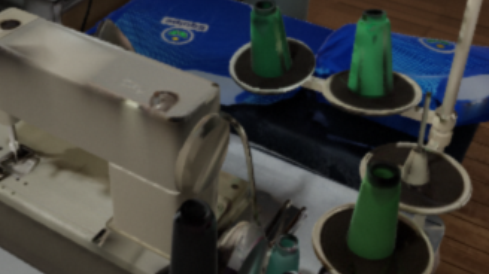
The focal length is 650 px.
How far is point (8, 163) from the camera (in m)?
0.838
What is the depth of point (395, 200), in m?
0.591
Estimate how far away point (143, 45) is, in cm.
113.8
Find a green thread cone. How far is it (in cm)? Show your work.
Position in the image: (376, 201)
Endpoints: (355, 206), (397, 212)
Apparent size = √((397 - 355)² + (212 - 206)²) = 42 px
True size ≈ 3.9 cm
Distance from the camera = focal length × true size / apparent size = 650 × 3.9 / 42 = 60.4 cm
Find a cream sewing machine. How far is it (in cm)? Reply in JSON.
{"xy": [90, 136], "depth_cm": 69.1}
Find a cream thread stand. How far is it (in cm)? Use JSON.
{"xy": [421, 179], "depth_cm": 72.4}
